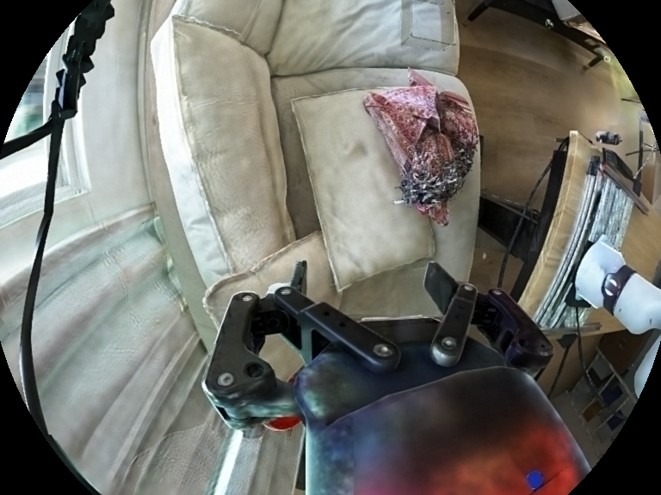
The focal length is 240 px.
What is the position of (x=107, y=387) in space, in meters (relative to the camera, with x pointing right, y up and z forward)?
(-0.483, -0.302, 0.280)

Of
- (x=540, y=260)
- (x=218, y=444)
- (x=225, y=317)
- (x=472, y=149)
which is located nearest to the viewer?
(x=225, y=317)

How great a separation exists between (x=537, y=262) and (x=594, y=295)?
18.5cm

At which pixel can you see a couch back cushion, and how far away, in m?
[203, 129], 0.372 m

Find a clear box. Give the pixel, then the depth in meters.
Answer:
(428, 30), 0.417 meters

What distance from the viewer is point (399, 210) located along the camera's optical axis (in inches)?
24.73

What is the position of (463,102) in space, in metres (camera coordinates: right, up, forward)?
(0.359, 0.391, 0.484)

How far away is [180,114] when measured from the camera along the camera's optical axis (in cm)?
33.1

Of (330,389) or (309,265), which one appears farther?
(309,265)

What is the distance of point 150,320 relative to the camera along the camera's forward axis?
1.594 ft

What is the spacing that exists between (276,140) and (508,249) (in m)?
0.758

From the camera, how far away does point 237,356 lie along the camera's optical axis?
0.072 metres

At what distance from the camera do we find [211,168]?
408mm

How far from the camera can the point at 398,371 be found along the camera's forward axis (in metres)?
0.069

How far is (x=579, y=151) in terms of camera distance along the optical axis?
11.44 inches

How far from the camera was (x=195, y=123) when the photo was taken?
0.359 meters

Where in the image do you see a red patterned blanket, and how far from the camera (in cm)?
(410, 131), 44.9 cm

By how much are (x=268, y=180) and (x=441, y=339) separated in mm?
587

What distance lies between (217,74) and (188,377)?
0.812 meters

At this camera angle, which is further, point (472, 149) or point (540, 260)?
point (472, 149)
